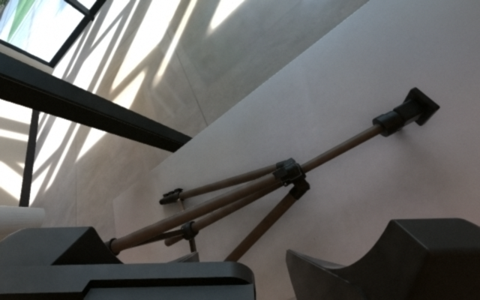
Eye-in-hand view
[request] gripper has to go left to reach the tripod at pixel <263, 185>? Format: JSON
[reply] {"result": false}
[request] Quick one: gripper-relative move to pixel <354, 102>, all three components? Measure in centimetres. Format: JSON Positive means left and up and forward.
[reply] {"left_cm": -21.9, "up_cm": 7.9, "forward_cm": 26.5}
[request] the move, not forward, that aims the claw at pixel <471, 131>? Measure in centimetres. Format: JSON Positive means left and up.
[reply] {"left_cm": -33.8, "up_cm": 5.1}
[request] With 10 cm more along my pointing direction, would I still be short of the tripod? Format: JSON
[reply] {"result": true}
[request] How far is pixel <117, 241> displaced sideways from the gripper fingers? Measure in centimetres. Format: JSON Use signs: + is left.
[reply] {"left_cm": 18.1}
